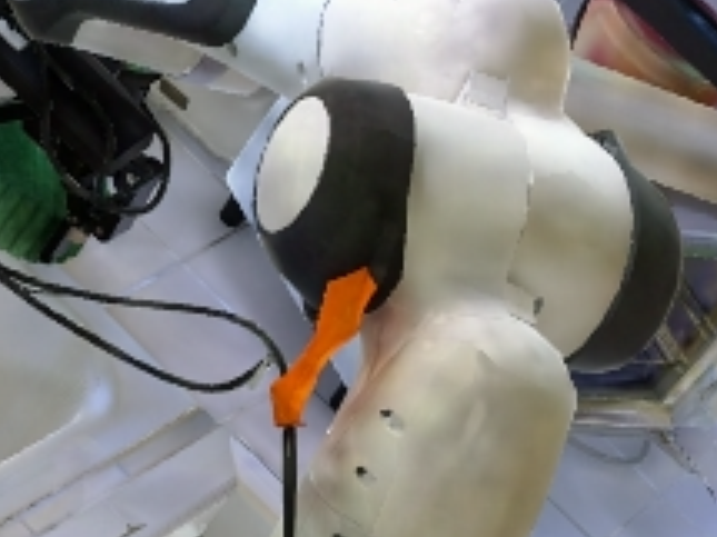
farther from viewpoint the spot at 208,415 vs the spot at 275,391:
the spot at 208,415
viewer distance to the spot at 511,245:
1.83 meters
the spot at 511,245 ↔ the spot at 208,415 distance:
0.74 meters
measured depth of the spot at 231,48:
2.03 meters
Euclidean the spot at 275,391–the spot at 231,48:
0.28 meters
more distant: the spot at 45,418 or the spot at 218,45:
the spot at 45,418
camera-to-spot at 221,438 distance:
2.53 meters
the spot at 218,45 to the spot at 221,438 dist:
0.56 meters
